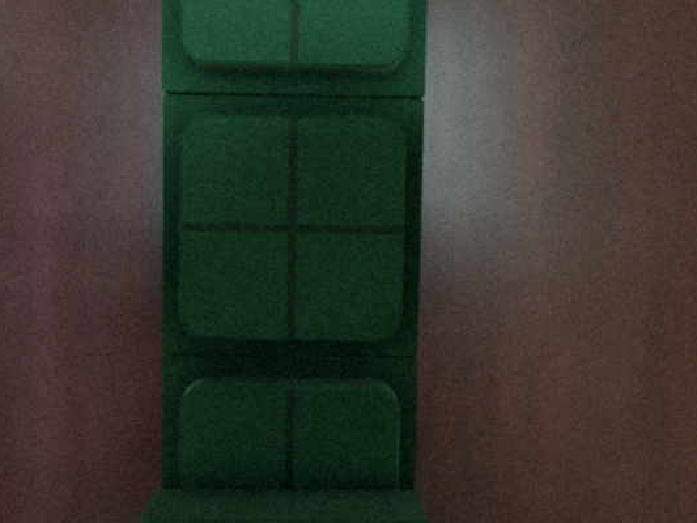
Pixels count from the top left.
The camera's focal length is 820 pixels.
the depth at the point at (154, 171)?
21.0 cm
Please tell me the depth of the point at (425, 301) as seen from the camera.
21.5 cm
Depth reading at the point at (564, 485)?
22.0 cm
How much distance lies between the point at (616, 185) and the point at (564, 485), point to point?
8.1 cm
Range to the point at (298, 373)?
10.1 cm
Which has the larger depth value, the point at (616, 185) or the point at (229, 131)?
the point at (616, 185)
